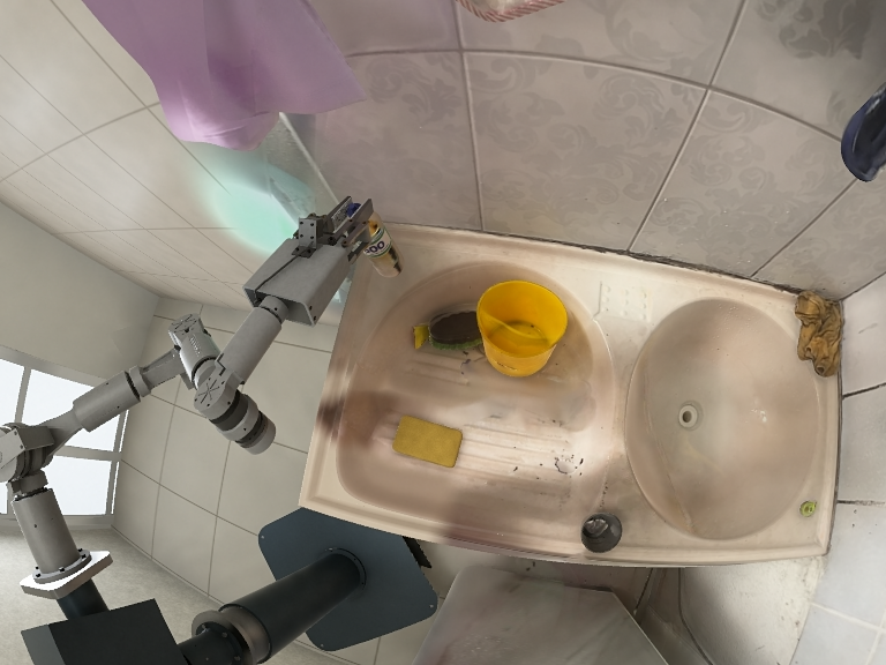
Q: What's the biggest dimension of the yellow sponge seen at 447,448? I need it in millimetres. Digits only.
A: 116
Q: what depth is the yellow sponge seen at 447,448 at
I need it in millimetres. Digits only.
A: 660
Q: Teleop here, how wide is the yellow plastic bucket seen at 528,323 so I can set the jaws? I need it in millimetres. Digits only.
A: 151
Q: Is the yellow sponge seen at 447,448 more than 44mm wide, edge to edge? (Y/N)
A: Y
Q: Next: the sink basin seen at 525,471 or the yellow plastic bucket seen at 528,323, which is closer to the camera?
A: sink basin
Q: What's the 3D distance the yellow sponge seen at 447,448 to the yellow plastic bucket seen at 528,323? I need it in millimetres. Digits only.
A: 307
